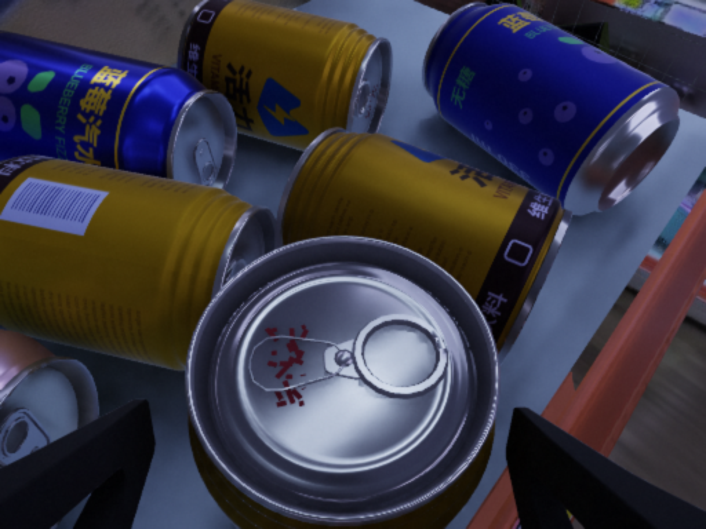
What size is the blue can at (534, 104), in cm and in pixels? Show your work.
Real size: about 12.7 cm
Endpoints: (427, 47), (653, 167)
Apparent size = sqrt((653 - 427)^2 + (167 - 47)^2) = 256 px
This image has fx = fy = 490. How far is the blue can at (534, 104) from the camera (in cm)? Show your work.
Depth = focal length * real size / apparent size = 490 * 12.7 / 256 = 24.3 cm
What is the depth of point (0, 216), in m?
0.15
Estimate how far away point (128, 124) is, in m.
0.19
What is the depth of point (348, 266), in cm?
11.1
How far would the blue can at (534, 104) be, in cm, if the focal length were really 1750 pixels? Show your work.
Depth = focal length * real size / apparent size = 1750 * 12.7 / 256 = 86.8 cm
